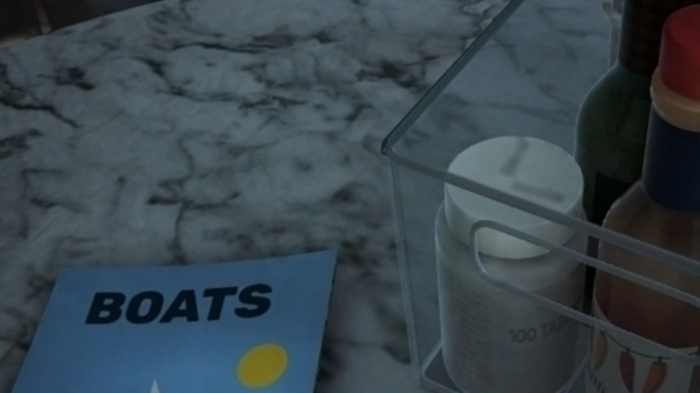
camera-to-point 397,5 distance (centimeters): 62.8
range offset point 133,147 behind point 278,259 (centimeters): 9.4
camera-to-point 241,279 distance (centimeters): 46.1
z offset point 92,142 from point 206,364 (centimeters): 13.1
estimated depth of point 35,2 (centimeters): 173.0
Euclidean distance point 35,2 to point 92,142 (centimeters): 125.6
